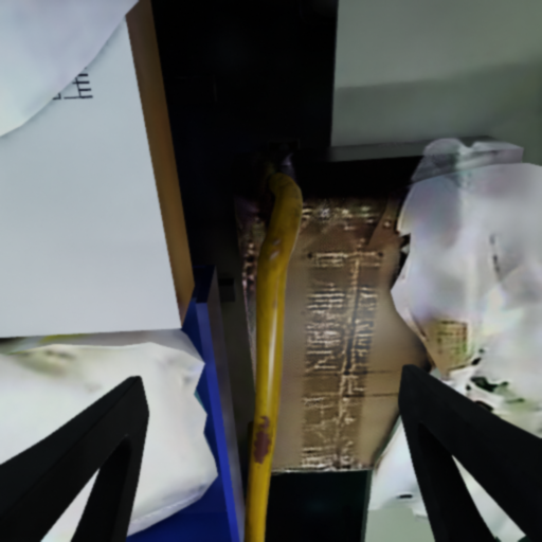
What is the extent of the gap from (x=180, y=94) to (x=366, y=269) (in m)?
0.60

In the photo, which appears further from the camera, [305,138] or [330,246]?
[305,138]

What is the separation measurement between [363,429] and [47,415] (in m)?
0.45

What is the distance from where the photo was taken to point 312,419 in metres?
0.60

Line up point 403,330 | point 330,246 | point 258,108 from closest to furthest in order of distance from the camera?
1. point 330,246
2. point 403,330
3. point 258,108

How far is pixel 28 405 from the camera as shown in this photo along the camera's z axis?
0.906 feet

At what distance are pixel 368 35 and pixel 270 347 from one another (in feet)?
1.14

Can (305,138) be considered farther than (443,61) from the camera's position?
Yes

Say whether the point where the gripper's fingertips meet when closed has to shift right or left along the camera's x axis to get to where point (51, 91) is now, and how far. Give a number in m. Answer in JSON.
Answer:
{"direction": "left", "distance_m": 0.103}

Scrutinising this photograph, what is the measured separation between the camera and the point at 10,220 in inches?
8.96

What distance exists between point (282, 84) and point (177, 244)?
0.74 m

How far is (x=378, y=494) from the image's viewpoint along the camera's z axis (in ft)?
2.10

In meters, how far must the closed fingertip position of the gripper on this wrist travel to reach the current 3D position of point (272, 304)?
0.23

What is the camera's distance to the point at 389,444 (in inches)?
23.68

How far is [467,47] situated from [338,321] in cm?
33.8

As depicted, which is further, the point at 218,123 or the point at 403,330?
the point at 218,123

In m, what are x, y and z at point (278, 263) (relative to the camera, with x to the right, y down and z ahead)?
(0.006, -0.006, 0.325)

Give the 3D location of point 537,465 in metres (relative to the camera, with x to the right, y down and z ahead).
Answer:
(0.039, 0.029, 0.062)

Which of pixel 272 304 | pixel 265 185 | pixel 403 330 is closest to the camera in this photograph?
pixel 272 304

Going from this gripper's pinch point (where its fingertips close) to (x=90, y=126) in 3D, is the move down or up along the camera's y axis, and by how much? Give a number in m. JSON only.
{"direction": "up", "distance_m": 0.103}

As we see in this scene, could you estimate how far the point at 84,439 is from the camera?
7.7cm

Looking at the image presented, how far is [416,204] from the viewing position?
0.44m

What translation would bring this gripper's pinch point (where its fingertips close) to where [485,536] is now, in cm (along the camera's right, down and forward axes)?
(4.4, 2.3, -2.7)

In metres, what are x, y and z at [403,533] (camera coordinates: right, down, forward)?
(0.278, 0.549, 0.872)

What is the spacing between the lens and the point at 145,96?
0.21m

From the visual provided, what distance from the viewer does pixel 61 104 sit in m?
0.20

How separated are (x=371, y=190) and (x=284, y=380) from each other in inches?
10.91
